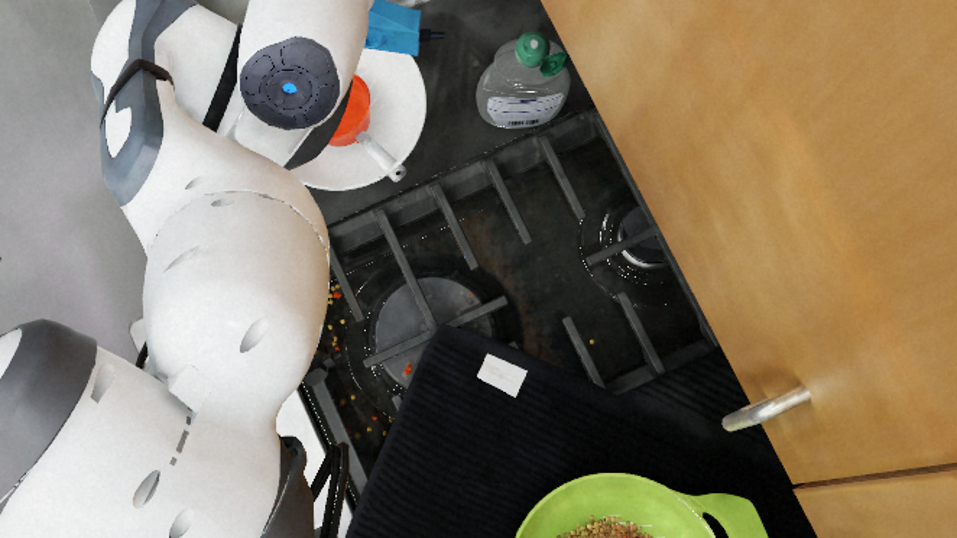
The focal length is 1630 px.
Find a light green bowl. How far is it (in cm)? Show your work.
Location: (668, 508)
Edges: (535, 505), (752, 505)
Apparent size = 752 − 535 = 217 px
Physical size ≈ 18.5 cm
Depth = focal length × physical size ÷ apparent size = 1630 × 18.5 ÷ 217 = 139.0 cm
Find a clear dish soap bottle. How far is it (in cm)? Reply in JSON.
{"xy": [518, 80], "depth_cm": 149.3}
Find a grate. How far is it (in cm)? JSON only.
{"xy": [589, 130], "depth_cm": 157.2}
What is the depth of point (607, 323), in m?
1.57
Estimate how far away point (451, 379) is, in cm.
149.9
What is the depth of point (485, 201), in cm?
160.7
